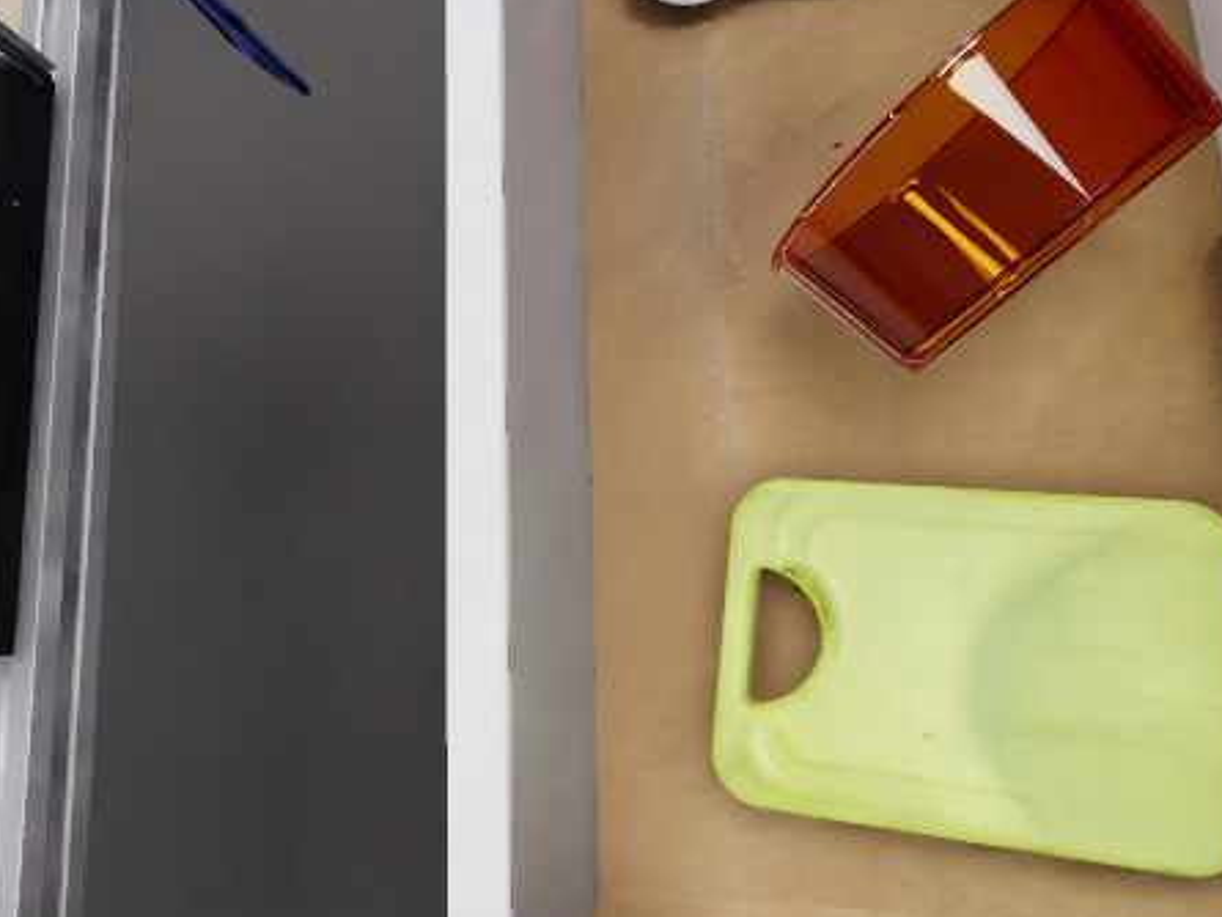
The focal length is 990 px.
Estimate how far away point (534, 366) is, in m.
0.23
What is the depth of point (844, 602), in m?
0.23
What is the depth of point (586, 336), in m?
0.27
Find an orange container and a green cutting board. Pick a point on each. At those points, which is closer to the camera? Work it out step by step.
Orange container: pixel (929, 267), depth: about 18.4 cm
Green cutting board: pixel (1009, 602), depth: about 22.2 cm
Compare the depths: 18.4 < 22.2
Closer to the camera: orange container
